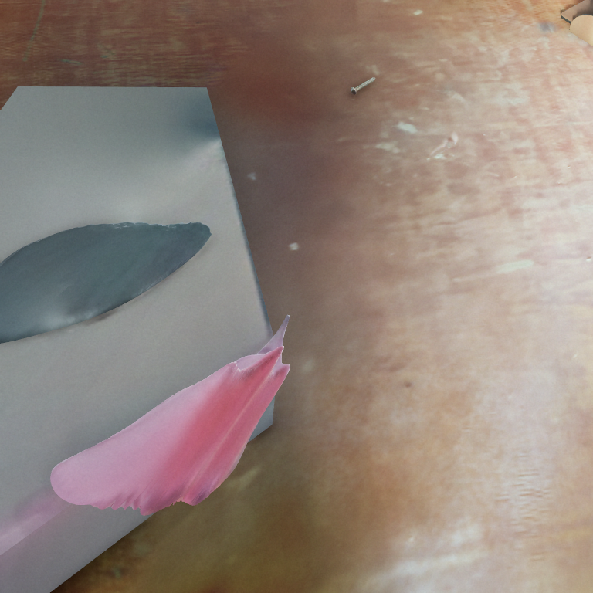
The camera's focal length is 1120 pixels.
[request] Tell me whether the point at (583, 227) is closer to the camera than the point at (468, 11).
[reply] yes
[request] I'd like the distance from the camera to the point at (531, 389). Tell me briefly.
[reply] Depth: 36.9 inches.
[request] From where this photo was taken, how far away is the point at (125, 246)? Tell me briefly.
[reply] Looks like 34.1 inches.
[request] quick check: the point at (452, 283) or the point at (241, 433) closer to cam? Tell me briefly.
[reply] Should be the point at (241, 433).
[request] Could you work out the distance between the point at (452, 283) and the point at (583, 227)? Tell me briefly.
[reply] 6.1 inches or so.
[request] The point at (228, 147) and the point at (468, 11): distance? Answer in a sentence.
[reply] It's about 14.4 inches.
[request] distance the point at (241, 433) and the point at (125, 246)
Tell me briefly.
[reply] About 7.1 inches apart.
